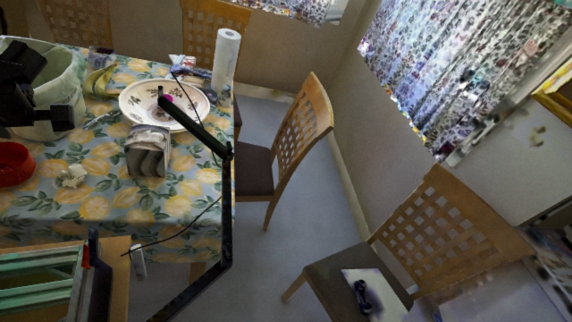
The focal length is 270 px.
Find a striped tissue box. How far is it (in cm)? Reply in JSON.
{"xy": [140, 157], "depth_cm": 81.6}
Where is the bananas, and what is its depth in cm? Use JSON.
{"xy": [100, 92], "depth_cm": 104.0}
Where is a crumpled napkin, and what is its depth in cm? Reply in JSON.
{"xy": [76, 175], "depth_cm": 77.8}
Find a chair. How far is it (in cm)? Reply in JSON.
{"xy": [323, 269], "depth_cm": 117.1}
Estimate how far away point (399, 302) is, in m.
1.158
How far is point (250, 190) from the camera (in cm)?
136.0
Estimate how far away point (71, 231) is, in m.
0.762
